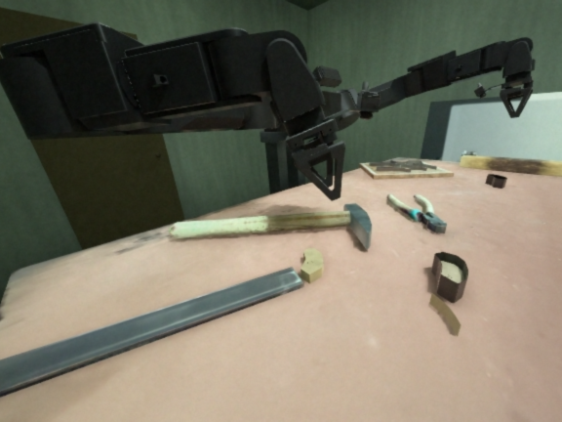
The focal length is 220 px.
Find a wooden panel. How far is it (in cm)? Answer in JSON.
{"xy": [427, 170], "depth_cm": 71.1}
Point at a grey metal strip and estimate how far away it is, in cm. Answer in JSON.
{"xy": [134, 332], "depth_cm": 19.0}
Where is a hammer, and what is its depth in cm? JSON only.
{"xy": [205, 229], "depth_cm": 34.3}
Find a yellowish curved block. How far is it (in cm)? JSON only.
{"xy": [314, 271], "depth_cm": 24.8}
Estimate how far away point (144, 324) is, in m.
0.197
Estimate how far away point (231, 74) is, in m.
0.258
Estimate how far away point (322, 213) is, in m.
0.366
